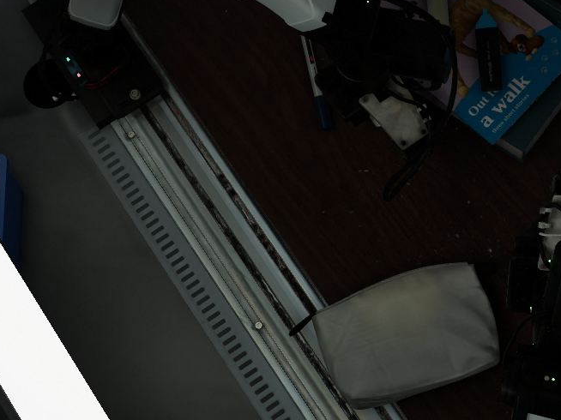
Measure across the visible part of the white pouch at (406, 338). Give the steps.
Actual span ≈ 12.9 cm
Edge pixels: (386, 279), (424, 391)
Span in pixels = √((424 - 386)² + (391 - 279)²) = 118 px
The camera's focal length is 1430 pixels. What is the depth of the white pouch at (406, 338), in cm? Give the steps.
Distance = focal length × actual span / span in pixels = 1430 × 12.9 / 118 = 156.3 cm
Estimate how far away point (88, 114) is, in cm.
173.0
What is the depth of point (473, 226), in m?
1.63
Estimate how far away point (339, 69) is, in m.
1.54
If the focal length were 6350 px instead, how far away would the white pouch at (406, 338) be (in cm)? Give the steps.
Distance = focal length × actual span / span in pixels = 6350 × 12.9 / 118 = 694.2 cm
